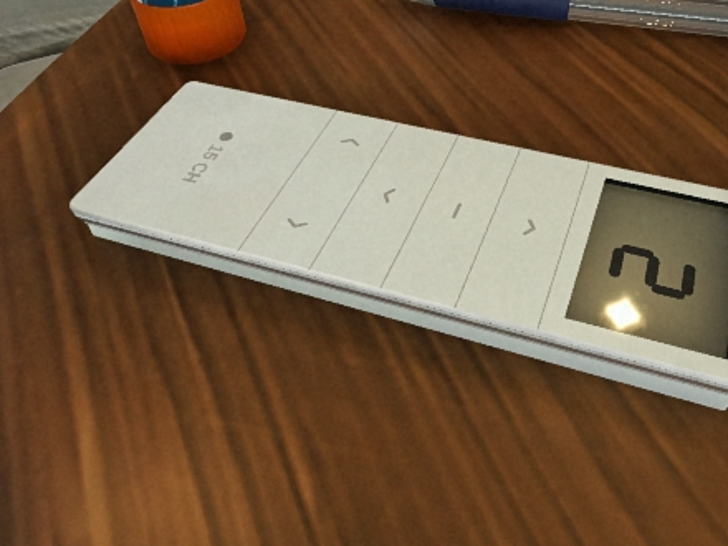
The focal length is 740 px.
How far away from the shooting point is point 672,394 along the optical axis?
0.415 ft

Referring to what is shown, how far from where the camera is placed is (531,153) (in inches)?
5.76

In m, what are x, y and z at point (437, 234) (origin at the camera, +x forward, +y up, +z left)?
(0.135, 0.007, -0.014)

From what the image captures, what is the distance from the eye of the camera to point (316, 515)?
122 millimetres

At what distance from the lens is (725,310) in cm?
12.0

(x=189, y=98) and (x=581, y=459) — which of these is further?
(x=189, y=98)

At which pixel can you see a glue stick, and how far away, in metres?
(191, 14), 0.192 metres

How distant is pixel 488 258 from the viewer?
0.130m

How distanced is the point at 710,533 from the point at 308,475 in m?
0.064

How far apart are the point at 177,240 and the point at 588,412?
0.081 m

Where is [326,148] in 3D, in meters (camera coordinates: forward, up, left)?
(0.153, 0.026, 0.007)

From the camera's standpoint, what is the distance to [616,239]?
5.19 inches

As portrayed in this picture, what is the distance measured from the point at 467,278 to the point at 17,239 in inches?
3.97

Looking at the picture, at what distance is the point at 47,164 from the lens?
0.182 meters

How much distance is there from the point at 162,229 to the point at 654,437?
96mm

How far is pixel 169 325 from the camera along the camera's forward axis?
5.86 inches

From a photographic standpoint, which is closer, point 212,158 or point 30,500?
point 30,500

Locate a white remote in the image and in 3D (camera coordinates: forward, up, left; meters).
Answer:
(315, 191), at (0.145, 0.016, 0.009)
